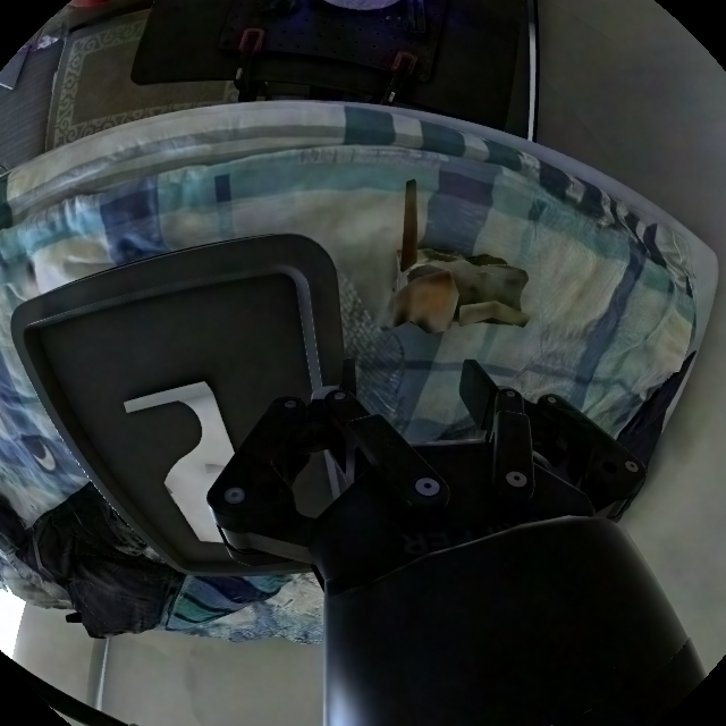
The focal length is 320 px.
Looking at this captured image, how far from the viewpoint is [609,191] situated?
0.965 ft

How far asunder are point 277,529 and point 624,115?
144.0 centimetres

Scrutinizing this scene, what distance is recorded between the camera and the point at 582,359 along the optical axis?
0.38 metres

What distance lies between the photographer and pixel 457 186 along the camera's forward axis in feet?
0.81

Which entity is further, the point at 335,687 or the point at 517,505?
the point at 517,505

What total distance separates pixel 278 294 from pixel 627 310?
477mm

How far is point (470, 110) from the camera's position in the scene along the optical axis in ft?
1.20

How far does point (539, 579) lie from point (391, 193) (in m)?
0.27

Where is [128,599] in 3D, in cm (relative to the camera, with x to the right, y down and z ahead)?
(-43.2, 43.6, 36.2)

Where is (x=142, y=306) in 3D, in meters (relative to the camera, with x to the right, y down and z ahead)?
(-0.136, -0.035, 0.163)

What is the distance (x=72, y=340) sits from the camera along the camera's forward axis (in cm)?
16.0

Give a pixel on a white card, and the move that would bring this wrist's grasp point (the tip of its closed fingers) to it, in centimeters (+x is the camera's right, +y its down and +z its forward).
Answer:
(186, 490), offset (-18.3, 10.9, 6.9)

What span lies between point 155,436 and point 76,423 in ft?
0.26

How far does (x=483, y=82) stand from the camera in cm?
34.0

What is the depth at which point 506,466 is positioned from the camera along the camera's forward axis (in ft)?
0.26

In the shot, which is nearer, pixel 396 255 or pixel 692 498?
pixel 396 255

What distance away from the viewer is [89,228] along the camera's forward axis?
0.20m

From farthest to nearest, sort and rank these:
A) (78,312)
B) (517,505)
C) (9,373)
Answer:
(9,373), (78,312), (517,505)
